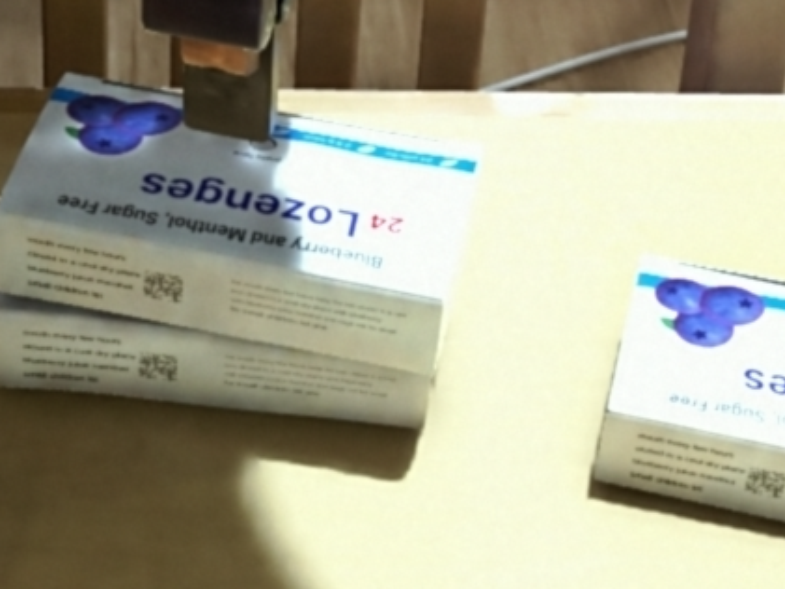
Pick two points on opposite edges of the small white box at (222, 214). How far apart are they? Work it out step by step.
Physical size ≈ 12.3 cm
Endpoints: (11, 173), (464, 261)
Size in the image = √((464 - 11)² + (261 - 173)²) = 461 px
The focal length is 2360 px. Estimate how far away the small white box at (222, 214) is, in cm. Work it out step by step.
Distance = focal length · physical size / size in the image = 2360 · 12.3 / 461 = 63.0 cm
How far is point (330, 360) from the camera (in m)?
0.644
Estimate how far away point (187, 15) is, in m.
0.519
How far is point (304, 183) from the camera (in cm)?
63.7
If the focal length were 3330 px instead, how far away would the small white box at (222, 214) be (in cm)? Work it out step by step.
Distance = focal length · physical size / size in the image = 3330 · 12.3 / 461 = 88.8 cm
